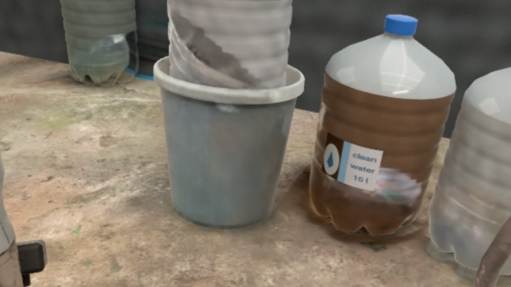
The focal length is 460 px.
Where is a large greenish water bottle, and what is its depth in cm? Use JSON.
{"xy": [99, 38], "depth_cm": 154.9}
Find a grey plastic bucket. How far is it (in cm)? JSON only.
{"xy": [207, 143], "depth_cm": 87.0}
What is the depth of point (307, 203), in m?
1.097
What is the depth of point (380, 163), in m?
0.893
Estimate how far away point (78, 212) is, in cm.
100.9
